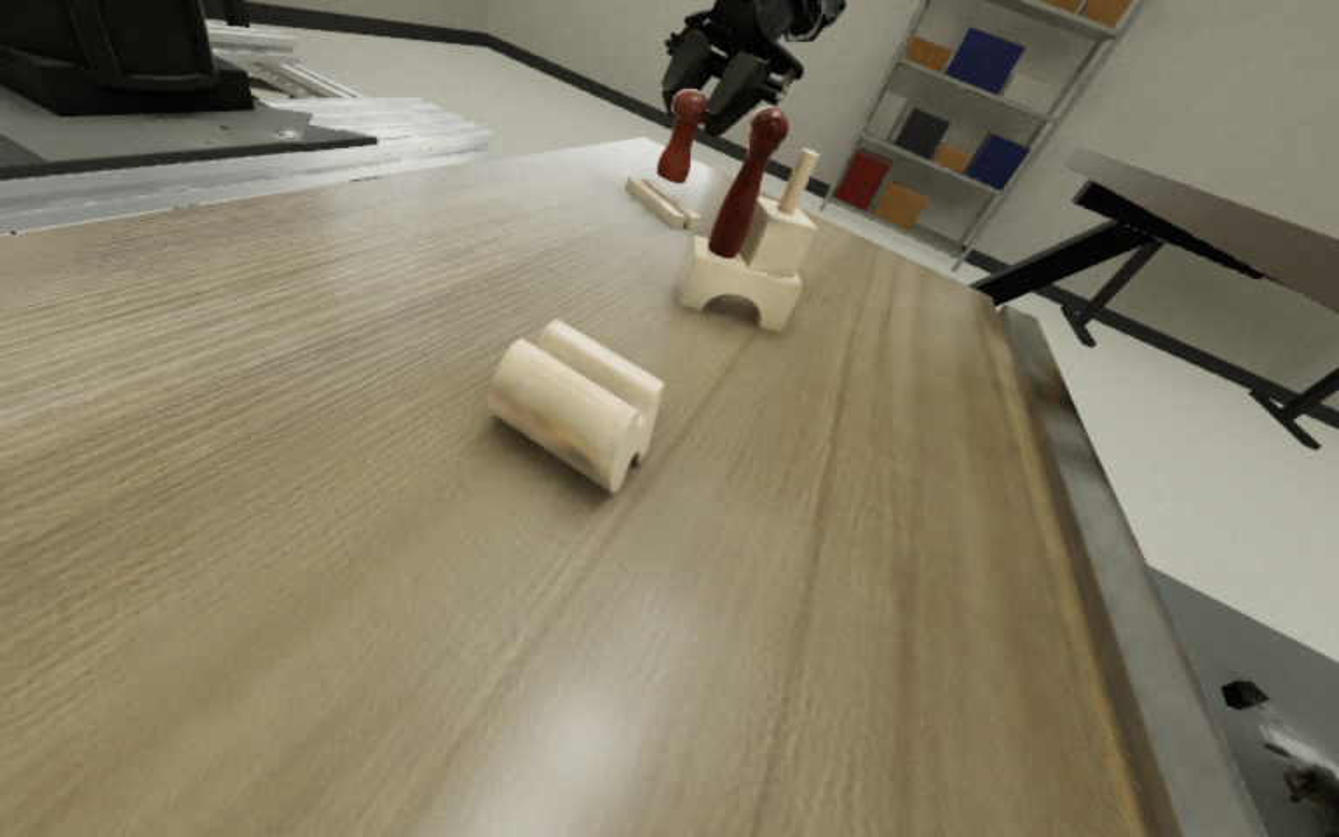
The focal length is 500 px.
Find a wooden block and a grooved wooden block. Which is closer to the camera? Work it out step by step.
Wooden block: pixel (700, 279), depth ≈ 27.4 cm
Grooved wooden block: pixel (595, 435), depth ≈ 15.0 cm
Comparison: 15.0 < 27.4
Answer: grooved wooden block
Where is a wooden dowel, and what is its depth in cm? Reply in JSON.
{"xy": [795, 178], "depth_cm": 25.5}
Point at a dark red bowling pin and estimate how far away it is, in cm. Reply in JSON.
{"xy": [722, 241], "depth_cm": 26.7}
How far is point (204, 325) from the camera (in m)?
0.170
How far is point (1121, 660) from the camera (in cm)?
18.4
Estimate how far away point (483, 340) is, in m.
0.208
